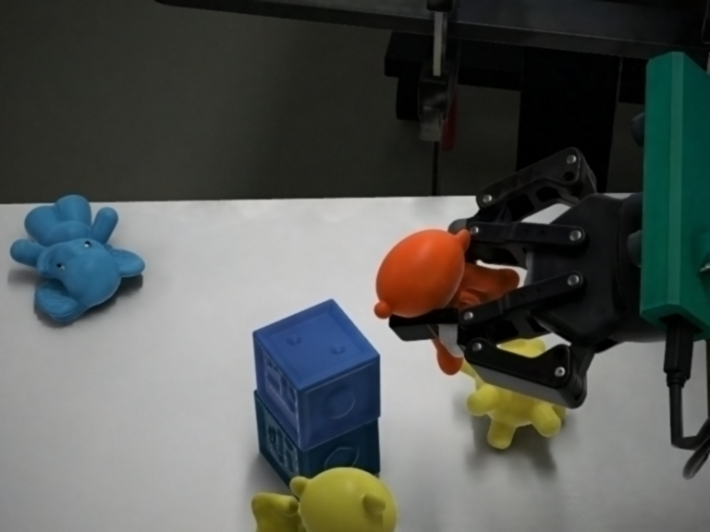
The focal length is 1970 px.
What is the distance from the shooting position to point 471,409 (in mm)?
1158

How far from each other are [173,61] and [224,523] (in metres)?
1.404

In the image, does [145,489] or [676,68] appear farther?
[145,489]

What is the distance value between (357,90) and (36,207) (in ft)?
3.703

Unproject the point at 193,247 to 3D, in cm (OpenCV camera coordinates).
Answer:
(-10.8, -1.3, 131.7)

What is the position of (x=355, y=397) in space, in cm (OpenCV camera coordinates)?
(0.0, 7.4, 111.2)

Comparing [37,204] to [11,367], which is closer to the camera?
[11,367]

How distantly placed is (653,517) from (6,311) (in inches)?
17.15

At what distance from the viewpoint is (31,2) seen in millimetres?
2574

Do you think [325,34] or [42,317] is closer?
[42,317]

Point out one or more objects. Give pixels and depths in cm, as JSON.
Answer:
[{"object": "orange toy", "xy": [420, 289], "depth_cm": 98.4}, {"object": "light blue toy", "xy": [76, 281], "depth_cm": 125.5}, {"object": "blue block", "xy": [307, 374], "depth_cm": 108.9}]

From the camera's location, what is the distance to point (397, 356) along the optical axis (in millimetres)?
1243

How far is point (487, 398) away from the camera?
1156 mm

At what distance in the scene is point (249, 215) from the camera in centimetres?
133.9

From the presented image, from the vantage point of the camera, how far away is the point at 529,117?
4.774ft

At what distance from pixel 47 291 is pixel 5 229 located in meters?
0.080

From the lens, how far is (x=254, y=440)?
3.917 feet

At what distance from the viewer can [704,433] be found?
0.784m
